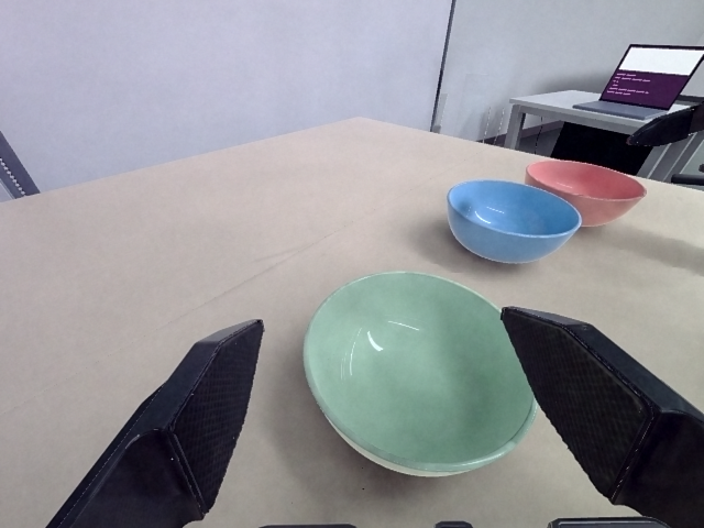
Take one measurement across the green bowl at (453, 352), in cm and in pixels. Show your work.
Real size ≈ 13.2 cm
Opposite edges: (375, 273), (454, 474)
Apparent size = sqrt((454 - 375)^2 + (474 - 273)^2) = 216 px
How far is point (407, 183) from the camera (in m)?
0.509
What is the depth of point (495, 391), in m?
0.190
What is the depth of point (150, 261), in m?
0.328
